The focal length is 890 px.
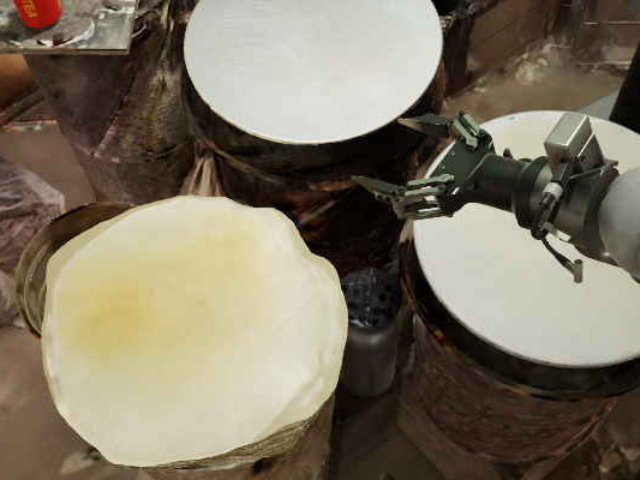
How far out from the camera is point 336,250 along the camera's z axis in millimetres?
1588

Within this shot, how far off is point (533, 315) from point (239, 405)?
0.389 m

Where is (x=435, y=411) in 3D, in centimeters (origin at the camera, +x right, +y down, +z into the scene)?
(19.9, 29.6, 153.3)

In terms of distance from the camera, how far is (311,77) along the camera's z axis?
4.372ft

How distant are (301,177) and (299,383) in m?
0.363

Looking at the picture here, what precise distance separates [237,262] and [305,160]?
9.50 inches

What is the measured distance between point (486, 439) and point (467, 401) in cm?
13.9

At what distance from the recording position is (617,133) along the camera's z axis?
1.263 metres

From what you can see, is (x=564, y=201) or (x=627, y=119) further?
(x=627, y=119)

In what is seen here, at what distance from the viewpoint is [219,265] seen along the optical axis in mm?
1213

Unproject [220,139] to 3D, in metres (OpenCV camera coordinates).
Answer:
(-0.156, -0.157, 1.393)

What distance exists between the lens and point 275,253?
122.0cm

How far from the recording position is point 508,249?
117.7 centimetres

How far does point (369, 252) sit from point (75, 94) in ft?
2.095

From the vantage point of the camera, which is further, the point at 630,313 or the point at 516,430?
the point at 516,430

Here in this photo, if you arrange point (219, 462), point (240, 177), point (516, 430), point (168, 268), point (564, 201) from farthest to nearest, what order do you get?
1. point (240, 177)
2. point (516, 430)
3. point (168, 268)
4. point (219, 462)
5. point (564, 201)

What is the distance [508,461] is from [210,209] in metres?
0.693

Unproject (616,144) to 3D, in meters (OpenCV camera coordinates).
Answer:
(0.420, -0.135, 1.254)

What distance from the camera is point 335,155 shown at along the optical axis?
4.529 ft

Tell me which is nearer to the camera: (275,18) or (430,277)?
(430,277)

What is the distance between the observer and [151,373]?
1142mm

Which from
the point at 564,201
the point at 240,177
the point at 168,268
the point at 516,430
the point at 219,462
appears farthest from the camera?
the point at 240,177

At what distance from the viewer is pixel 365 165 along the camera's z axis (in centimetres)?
136.8
